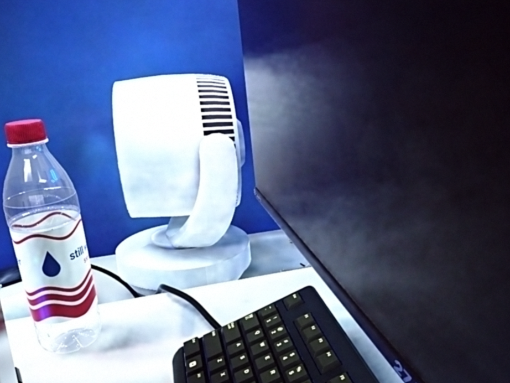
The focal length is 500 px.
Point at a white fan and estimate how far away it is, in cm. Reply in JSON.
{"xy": [166, 135], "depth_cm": 62.1}
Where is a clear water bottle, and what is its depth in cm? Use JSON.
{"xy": [57, 247], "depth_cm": 46.0}
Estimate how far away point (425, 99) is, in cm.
17.0
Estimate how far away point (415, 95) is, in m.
0.18
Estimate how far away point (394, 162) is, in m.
0.20
